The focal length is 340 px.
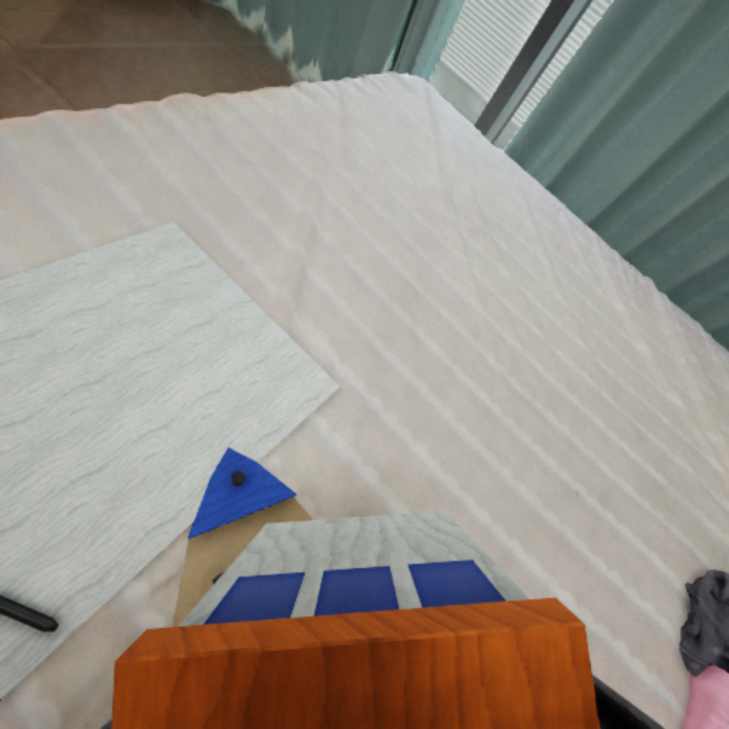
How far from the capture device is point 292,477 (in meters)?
0.38

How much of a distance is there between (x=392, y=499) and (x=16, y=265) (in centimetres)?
50.5

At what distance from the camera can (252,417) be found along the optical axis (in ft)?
1.28

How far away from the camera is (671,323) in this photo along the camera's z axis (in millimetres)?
906

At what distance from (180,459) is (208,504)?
0.514 feet

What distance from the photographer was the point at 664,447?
65.4cm

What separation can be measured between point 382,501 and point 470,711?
392mm

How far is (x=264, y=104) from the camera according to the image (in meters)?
0.70

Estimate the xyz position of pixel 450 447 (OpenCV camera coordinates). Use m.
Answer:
(0.121, 0.117, 0.479)

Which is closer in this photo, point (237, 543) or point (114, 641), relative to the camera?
point (237, 543)

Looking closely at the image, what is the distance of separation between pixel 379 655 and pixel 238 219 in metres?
0.59

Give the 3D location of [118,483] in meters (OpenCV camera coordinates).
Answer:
(-0.230, 0.111, 0.319)

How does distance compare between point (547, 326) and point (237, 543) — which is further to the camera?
point (547, 326)

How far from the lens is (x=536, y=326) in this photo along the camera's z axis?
26.90 inches

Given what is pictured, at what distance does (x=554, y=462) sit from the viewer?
1.760 ft

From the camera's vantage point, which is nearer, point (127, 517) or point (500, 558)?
point (127, 517)

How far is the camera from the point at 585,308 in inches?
30.99
